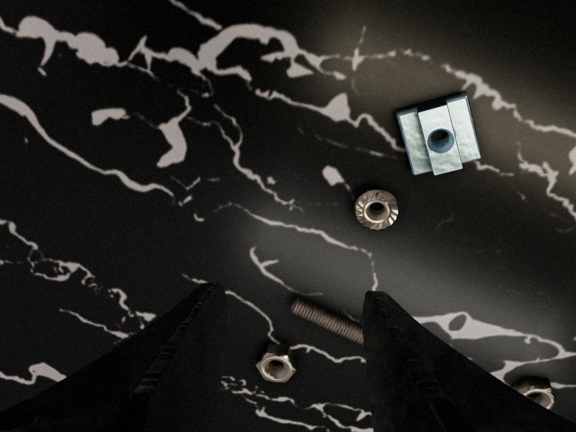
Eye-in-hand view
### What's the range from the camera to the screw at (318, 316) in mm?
223 millimeters.

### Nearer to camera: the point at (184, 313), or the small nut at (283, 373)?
The point at (184, 313).

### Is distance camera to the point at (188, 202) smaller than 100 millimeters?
No.

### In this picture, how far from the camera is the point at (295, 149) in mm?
202 millimeters.

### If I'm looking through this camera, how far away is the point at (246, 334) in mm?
238 millimeters.

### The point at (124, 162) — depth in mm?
211 millimeters.

